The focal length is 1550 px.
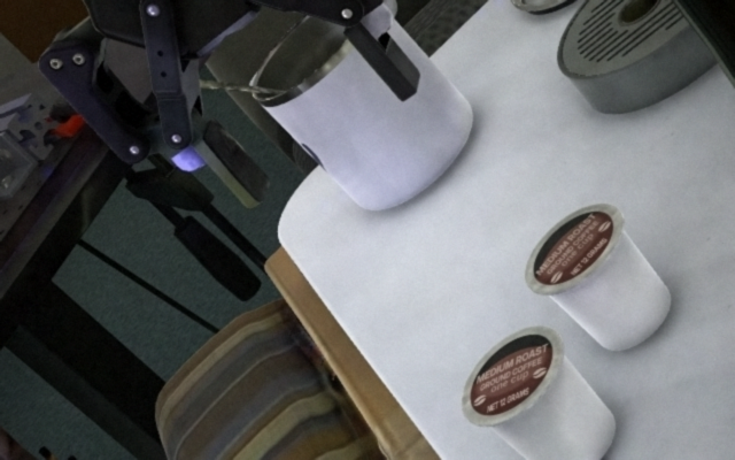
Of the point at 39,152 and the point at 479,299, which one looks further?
the point at 39,152

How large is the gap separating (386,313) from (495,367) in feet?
0.643

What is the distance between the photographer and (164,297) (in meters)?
1.270

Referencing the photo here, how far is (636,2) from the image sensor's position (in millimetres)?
811

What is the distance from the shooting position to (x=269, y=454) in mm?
902

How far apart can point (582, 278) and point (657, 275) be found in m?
0.047

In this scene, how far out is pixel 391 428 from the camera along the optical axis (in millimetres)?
802

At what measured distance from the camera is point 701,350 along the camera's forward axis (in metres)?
0.618

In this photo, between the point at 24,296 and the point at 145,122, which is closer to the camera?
the point at 145,122

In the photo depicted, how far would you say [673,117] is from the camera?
75.4 centimetres

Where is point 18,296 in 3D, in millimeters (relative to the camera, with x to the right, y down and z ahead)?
(-248, 47, 1099)

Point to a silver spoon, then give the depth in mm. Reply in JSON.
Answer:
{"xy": [221, 84], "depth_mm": 863}

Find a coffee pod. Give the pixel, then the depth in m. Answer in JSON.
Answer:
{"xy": [518, 369], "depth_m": 0.608}

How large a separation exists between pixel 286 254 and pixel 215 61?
118.3cm

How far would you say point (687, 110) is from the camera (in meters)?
0.750

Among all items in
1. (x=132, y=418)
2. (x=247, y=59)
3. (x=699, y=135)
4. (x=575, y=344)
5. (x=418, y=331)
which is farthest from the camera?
(x=247, y=59)

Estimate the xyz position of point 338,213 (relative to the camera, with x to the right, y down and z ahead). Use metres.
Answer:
(-0.018, -0.010, 0.937)

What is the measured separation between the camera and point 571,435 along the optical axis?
0.603 metres

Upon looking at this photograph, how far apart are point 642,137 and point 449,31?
16.60 inches
